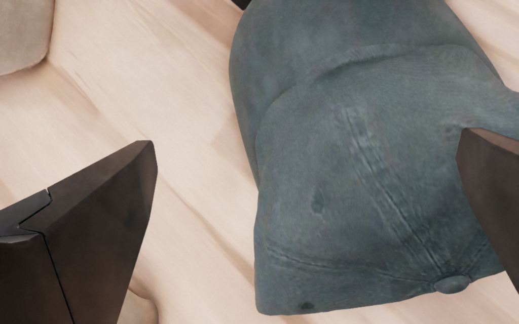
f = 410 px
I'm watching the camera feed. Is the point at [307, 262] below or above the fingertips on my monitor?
below
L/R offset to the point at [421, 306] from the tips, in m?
right 0.086m
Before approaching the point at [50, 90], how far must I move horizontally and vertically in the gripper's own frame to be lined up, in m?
left 0.208m, then down 0.083m
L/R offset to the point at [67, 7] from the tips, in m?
left 0.191m
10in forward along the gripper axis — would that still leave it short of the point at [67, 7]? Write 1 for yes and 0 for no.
1
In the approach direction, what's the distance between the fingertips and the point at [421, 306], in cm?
7.1cm
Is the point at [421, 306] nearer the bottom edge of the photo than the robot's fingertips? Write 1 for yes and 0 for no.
1
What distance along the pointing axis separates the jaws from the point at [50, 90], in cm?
27.1cm
